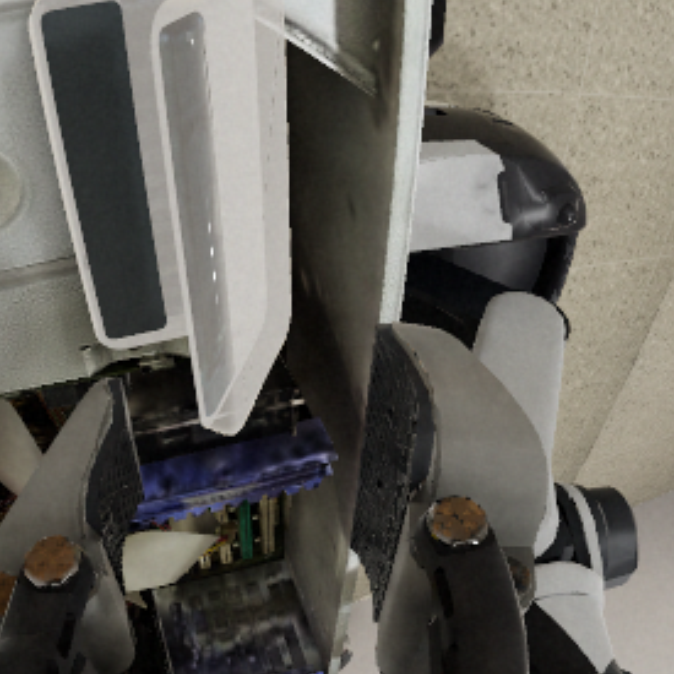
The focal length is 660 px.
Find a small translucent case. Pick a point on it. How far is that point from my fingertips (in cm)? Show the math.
Where the fingertips would meet: pixel (246, 382), depth ≈ 13.2 cm
Small translucent case: pixel (202, 202), depth ≈ 14.3 cm
Forward = object depth − fingertip depth = 14.3 − 13.2 = 1.1 cm
Right of the fingertips ≈ -1.0 cm
Down from the fingertips ≈ -4.0 cm
Total distance = √(forward² + right² + down²) = √(1.1² + (-1.0)² + (-4.0)²) = 4.3 cm
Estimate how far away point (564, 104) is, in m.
1.279
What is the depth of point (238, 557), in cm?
62.7
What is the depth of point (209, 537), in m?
0.356
